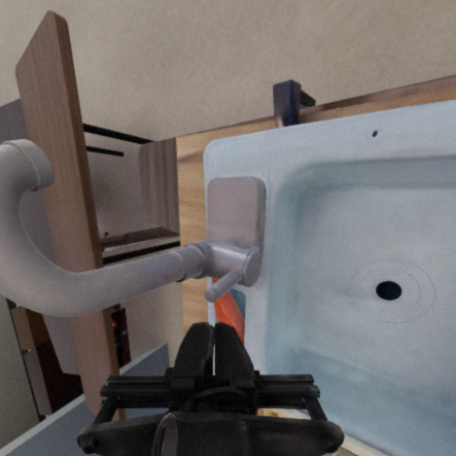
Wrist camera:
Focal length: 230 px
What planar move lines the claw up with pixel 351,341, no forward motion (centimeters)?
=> 13.4 right, 4.9 down
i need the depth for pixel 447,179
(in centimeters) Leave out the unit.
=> 15.3
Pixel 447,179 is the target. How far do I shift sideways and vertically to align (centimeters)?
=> 15.7 right, 10.1 up
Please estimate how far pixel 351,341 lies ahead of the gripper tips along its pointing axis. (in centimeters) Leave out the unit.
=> 6.5
